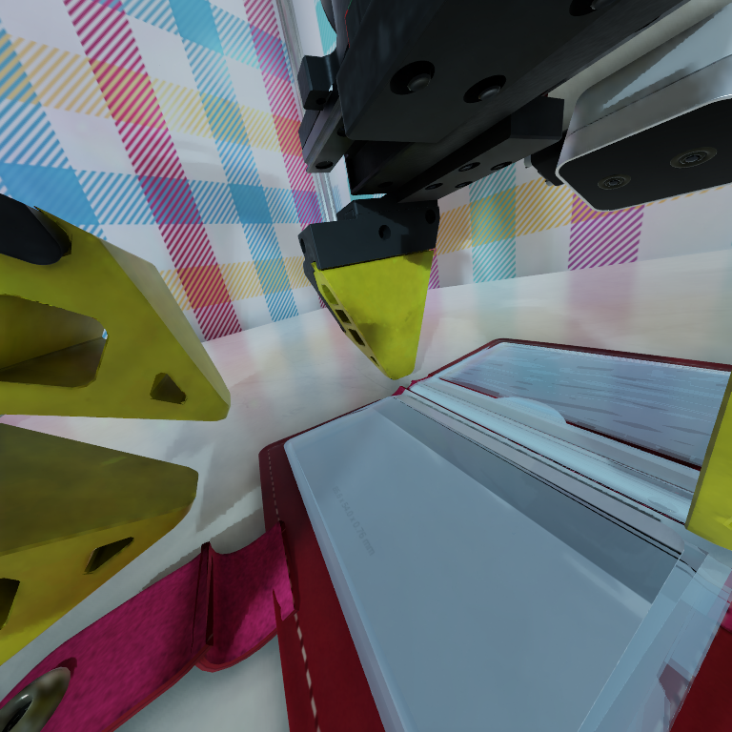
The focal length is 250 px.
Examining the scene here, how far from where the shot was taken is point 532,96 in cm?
5.4

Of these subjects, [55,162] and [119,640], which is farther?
[55,162]

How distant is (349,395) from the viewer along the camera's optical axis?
0.469 ft

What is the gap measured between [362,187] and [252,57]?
2.999 ft

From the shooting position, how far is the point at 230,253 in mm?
621

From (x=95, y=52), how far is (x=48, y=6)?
59 millimetres

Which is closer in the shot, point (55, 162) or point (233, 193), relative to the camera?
point (55, 162)

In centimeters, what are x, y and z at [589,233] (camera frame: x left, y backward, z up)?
(-38.6, -43.3, 22.9)

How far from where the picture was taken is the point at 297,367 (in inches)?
8.51

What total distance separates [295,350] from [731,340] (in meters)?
0.297

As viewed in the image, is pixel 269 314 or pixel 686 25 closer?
pixel 686 25

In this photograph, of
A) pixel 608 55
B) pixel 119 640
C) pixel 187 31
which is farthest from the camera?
pixel 187 31

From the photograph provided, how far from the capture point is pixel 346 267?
10.2 cm

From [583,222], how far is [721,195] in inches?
5.54

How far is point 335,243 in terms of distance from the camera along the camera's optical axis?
0.098 m

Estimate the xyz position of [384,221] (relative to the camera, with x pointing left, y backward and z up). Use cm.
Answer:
(-0.8, -10.6, 6.1)

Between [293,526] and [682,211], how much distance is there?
24.38 inches

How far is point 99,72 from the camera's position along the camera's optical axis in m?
0.448

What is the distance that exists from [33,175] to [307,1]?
0.732m

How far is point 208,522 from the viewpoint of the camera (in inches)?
3.03

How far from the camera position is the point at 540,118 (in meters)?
0.066

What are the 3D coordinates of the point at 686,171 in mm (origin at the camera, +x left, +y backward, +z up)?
(-101, -79, 62)

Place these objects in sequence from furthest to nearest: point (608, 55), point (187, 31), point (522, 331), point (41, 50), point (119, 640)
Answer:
point (187, 31)
point (41, 50)
point (522, 331)
point (608, 55)
point (119, 640)
